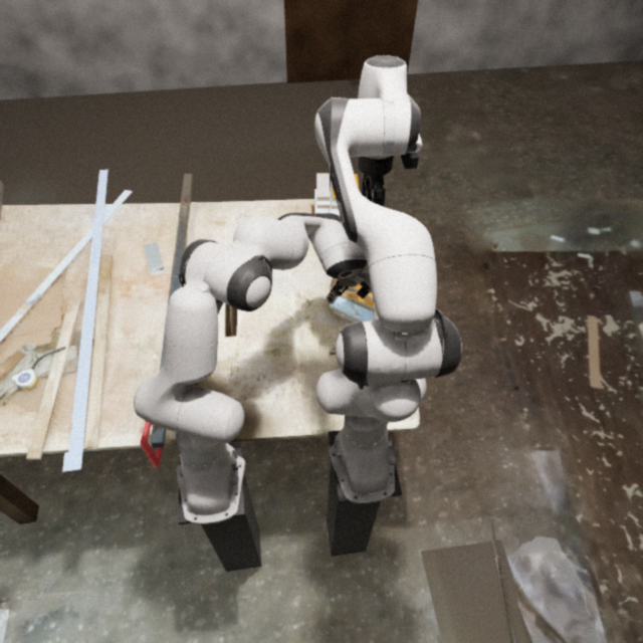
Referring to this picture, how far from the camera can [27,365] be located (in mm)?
1639

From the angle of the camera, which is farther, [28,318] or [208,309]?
[28,318]

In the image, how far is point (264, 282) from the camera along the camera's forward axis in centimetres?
106.1

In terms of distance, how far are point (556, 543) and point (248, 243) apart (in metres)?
1.883

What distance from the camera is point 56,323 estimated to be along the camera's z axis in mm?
1769

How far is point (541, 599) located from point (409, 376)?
164.4 cm

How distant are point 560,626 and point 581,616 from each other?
10.5 centimetres

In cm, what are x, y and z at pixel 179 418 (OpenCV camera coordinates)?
(-30.7, 20.9, 115.4)

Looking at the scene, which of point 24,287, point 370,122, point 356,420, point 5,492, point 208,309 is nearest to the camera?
point 370,122

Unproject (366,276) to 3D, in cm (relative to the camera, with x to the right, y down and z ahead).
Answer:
(12.5, -12.5, 149.6)

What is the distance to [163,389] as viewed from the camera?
113.1cm

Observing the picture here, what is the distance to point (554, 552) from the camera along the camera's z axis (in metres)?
2.161

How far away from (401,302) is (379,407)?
0.741 feet

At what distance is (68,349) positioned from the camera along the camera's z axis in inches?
66.85

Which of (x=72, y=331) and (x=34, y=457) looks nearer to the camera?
(x=34, y=457)

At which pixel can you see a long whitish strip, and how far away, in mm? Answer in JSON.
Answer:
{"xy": [8, 328], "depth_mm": 1727}

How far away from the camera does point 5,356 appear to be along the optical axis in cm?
168.7

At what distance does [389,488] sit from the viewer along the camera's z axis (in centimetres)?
143.3

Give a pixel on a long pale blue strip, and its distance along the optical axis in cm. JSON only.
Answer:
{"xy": [80, 415], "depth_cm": 156.0}

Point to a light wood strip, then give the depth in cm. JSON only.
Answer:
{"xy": [62, 342], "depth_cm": 171.1}
